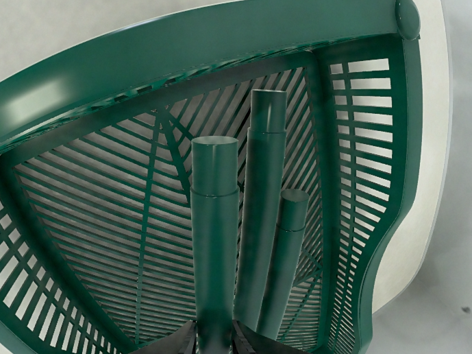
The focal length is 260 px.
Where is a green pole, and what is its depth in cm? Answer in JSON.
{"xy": [219, 214], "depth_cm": 10.0}
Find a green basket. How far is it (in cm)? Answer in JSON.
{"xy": [107, 78], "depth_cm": 6.1}
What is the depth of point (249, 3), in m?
0.065
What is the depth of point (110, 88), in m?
0.062
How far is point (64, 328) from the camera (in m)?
0.116
